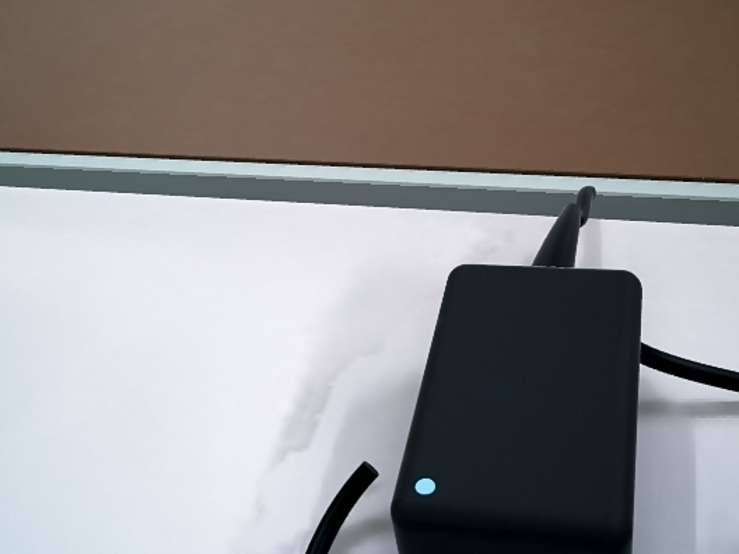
I want to know how far the spot at pixel (x=461, y=200) is from the spot at pixel (x=484, y=437). Give it in m. Roughly is fine. Use a full sentence.
Answer: A string stretched from the spot at pixel (x=461, y=200) to the spot at pixel (x=484, y=437) would measure 0.13 m.
Compute the depth of the adapter near (x=497, y=371) in camera coordinates. Give it in m. Roughly is fine. Use a full sentence.
Answer: The adapter near (x=497, y=371) appears at a camera distance of 0.20 m.
Which of the spot at pixel (x=461, y=200) and the spot at pixel (x=149, y=24) is at the greater distance from the camera? Use a full sentence.
Answer: Seen from the camera, of the spot at pixel (x=461, y=200) and the spot at pixel (x=149, y=24) the further one is the spot at pixel (x=149, y=24).
depth of the spot at pixel (x=121, y=80)
Give it in m. Roughly is fine. Use a full sentence.
Answer: Measured from the camera, the spot at pixel (x=121, y=80) is 0.38 m away.
What depth does the camera see the spot at pixel (x=484, y=437) at, in m? Roughly is fine. Use a full sentence.
Answer: Seen from the camera, the spot at pixel (x=484, y=437) lies at a depth of 0.19 m.
